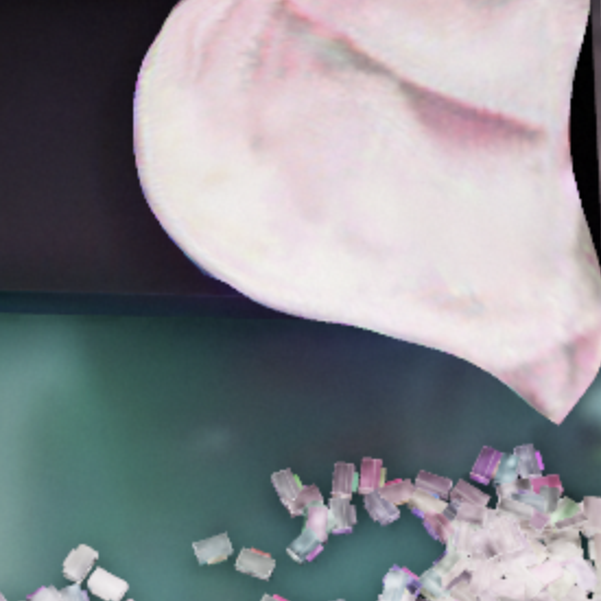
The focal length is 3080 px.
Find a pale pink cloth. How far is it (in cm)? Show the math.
Pixel: (355, 175)
Edge pixels: (149, 207), (574, 184)
Apparent size = √((574 − 149)² + (207 − 184)²) = 426 px
Physical size ≈ 11.7 cm
Distance = focal length × physical size ÷ apparent size = 3080 × 11.7 ÷ 426 = 84.6 cm
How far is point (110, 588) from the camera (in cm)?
81.8
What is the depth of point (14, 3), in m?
0.909
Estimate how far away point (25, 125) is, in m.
0.885
